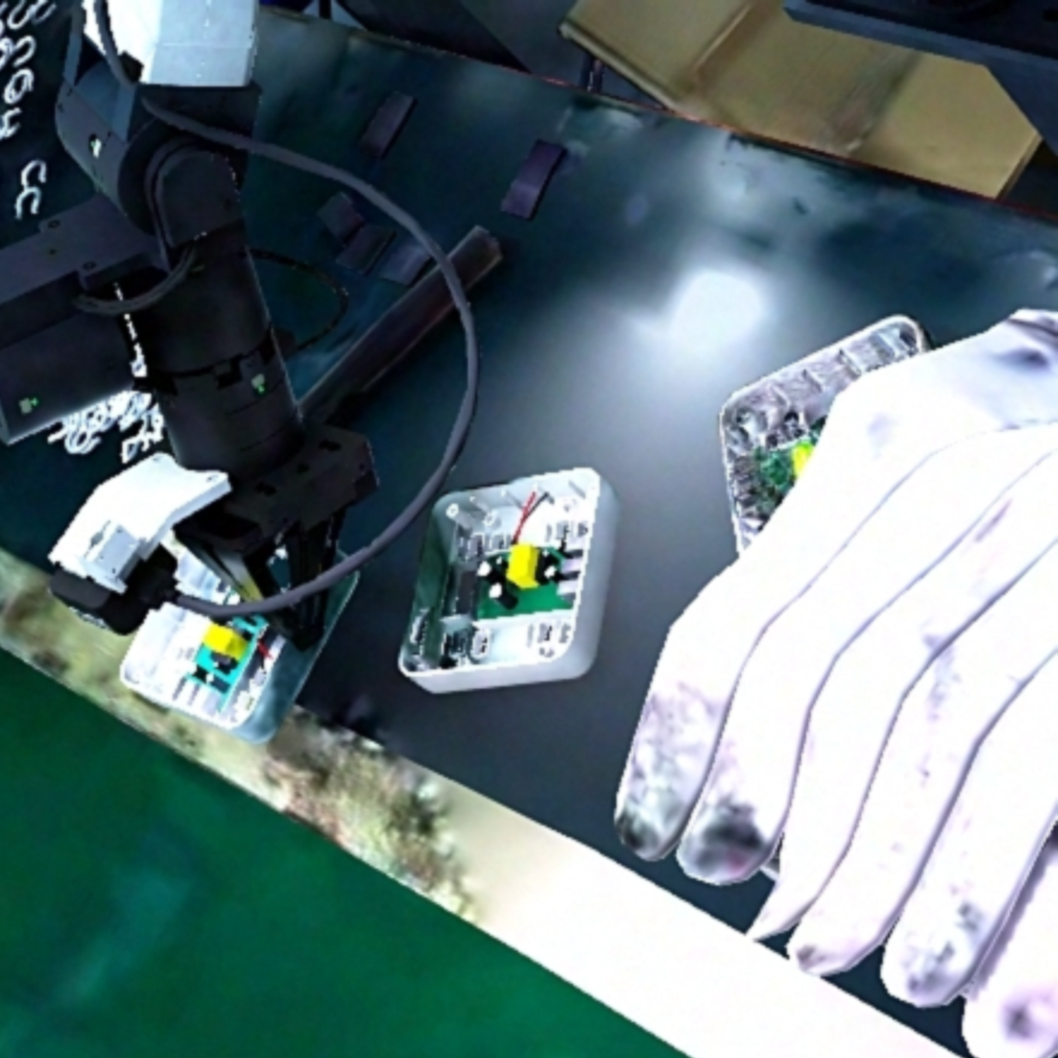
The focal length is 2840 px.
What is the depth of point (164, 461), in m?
1.234
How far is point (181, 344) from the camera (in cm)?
118.2
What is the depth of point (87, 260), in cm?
114.9
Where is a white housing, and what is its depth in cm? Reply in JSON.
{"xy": [519, 576], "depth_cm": 129.8}
